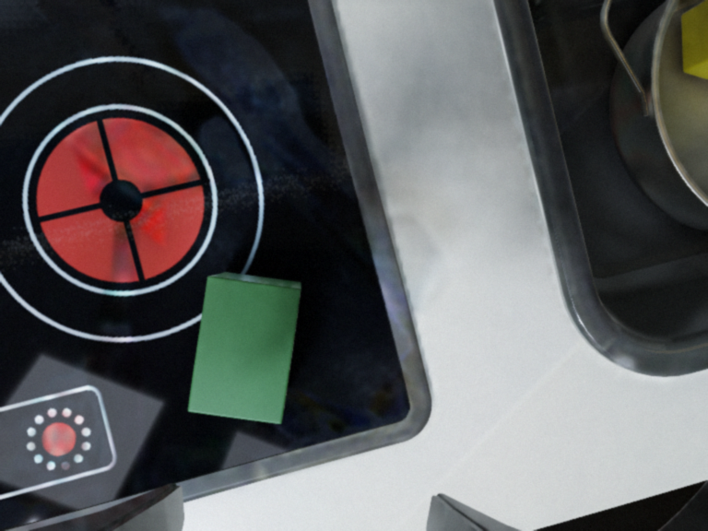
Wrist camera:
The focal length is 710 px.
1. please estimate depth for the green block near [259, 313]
The depth is 197 mm.
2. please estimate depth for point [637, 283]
The depth is 309 mm.
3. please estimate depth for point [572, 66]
The depth is 311 mm.
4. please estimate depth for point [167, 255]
The depth is 233 mm.
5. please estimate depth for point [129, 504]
The depth is 125 mm.
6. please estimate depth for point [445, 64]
The depth is 244 mm.
